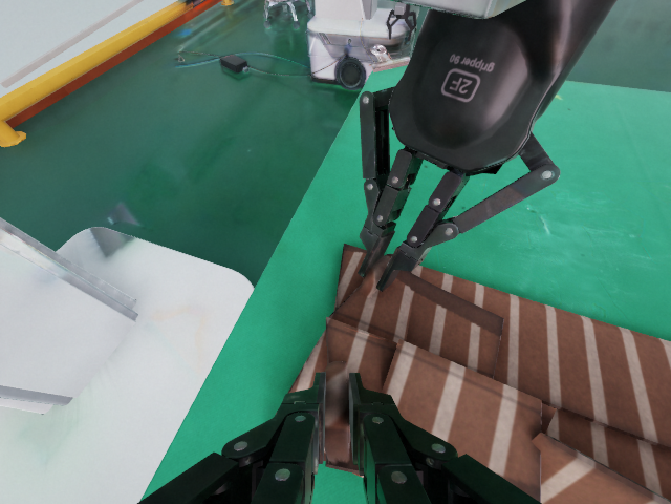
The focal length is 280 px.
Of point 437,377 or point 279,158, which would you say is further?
point 279,158

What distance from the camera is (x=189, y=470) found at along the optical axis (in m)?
0.07

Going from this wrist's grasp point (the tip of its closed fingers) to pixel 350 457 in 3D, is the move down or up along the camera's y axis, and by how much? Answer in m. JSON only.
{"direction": "down", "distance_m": 0.023}

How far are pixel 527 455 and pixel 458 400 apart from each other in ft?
0.11

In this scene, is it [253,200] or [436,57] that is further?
[253,200]

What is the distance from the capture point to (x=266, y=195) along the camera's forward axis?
1252 millimetres

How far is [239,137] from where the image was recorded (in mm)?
1512

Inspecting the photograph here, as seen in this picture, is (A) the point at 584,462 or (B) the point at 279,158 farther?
(B) the point at 279,158

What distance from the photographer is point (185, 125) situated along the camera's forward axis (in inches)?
62.41

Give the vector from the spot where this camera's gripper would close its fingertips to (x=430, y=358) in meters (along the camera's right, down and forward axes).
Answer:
(0.051, -0.015, 0.006)

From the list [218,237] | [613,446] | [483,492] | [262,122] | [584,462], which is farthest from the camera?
[262,122]

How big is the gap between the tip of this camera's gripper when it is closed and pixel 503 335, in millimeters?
138

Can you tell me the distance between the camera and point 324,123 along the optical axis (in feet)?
5.15

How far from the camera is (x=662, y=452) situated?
16.8cm

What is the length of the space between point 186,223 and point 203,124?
2.457 ft

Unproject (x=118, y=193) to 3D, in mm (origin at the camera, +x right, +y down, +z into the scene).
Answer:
(-999, -269, 1278)

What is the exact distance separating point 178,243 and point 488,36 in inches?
47.73

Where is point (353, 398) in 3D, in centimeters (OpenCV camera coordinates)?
(0.7, 5.9, 11.2)

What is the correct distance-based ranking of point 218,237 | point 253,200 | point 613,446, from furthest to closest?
point 253,200, point 218,237, point 613,446

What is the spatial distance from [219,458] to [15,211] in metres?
1.82

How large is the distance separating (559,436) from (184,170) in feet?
5.15

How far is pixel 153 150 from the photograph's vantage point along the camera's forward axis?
4.780 feet

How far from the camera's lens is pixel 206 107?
5.547 feet

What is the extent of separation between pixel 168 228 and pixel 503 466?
4.274ft

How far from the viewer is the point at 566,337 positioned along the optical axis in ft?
0.67

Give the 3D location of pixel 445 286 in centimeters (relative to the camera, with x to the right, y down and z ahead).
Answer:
(9.0, 2.8, 22.8)

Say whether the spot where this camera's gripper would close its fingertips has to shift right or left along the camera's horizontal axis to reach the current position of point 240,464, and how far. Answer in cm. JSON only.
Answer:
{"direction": "left", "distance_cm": 2.7}
